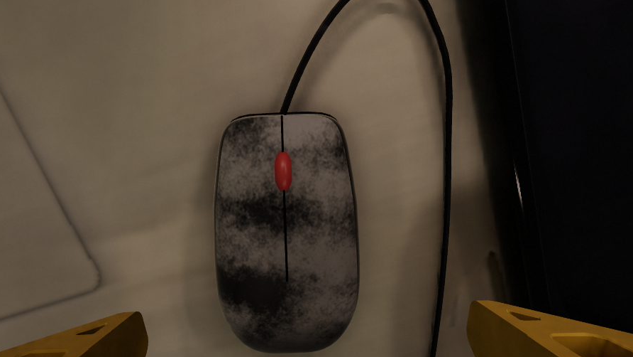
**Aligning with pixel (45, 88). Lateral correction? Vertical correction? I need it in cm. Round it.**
Left: 11 centimeters / up: 6 centimeters.

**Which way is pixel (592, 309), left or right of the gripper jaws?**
Right.

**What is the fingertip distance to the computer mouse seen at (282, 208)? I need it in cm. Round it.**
3 centimeters.

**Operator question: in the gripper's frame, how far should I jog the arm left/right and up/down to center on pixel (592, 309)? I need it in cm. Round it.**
Right: 15 centimeters / down: 4 centimeters.

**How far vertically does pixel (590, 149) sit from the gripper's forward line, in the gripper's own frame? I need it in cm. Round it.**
Up: 4 centimeters.

